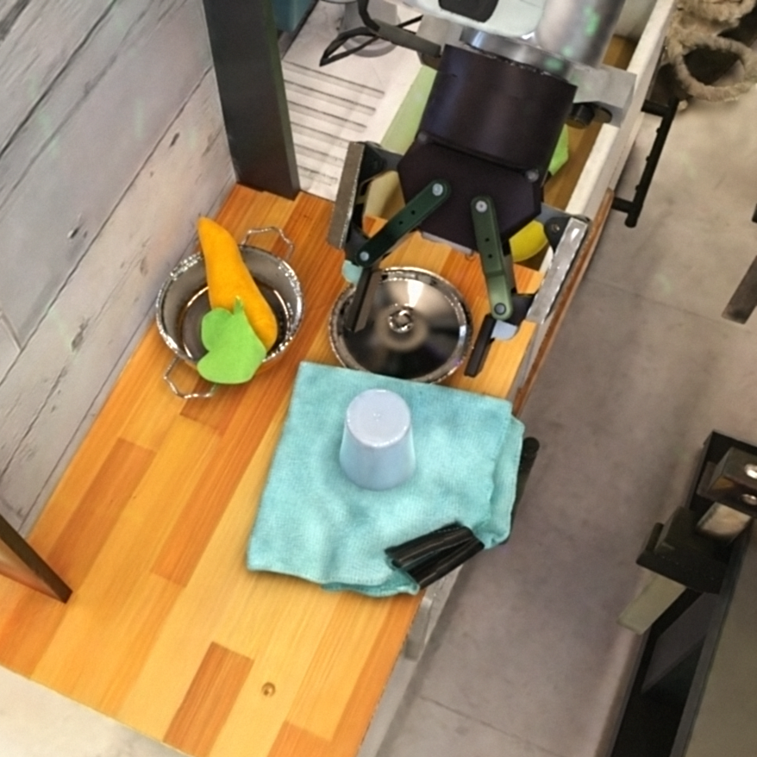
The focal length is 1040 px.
how wide is the light blue cup at pixel <378, 416>, more than 8 cm?
Options: No | Yes
=> No
